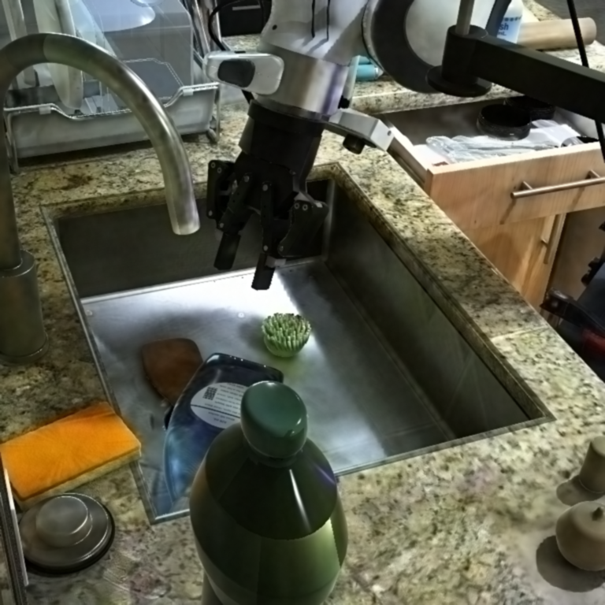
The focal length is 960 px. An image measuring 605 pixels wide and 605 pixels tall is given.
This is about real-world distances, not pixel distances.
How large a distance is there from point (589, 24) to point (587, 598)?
3.978 feet

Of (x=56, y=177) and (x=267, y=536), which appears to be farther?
(x=56, y=177)

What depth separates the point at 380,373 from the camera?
122.0cm

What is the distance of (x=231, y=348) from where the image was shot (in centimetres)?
124.8

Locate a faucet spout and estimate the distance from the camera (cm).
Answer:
[83,57], 72.6 cm

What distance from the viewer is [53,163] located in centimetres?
128.3

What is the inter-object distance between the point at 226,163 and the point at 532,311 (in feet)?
1.29

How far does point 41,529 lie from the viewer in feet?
2.52

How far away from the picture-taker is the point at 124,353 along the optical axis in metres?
1.23

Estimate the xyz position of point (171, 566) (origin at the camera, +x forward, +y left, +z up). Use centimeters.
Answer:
(77.8, 10.7, -21.5)

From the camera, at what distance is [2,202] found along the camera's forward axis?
0.86 m

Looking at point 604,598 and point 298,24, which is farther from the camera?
point 298,24

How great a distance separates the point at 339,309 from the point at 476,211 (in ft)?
1.05

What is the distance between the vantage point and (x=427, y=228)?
121.1 cm

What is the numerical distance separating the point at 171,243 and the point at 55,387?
15.73 inches

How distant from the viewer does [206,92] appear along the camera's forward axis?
1.30 m

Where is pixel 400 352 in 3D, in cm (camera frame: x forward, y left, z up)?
(123.1, -12.6, -6.4)

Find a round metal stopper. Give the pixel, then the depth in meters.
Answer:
(84,521), 0.778 meters

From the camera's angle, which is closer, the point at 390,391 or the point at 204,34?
the point at 390,391
